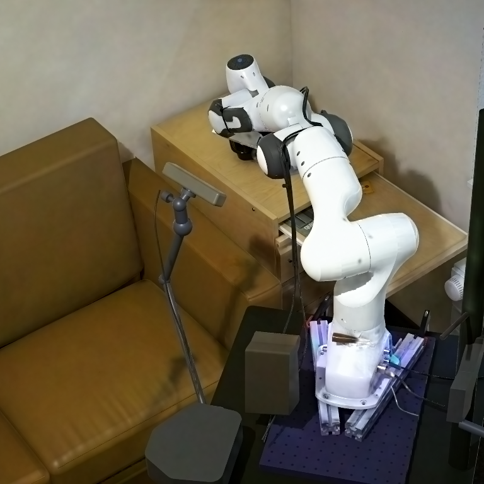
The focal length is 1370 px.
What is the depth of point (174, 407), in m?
3.511
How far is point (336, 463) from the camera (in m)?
2.917
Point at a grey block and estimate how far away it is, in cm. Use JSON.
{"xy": [181, 442], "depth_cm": 288.1}
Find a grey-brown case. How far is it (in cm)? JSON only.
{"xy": [275, 360], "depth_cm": 284.0}
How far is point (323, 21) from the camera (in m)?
3.888
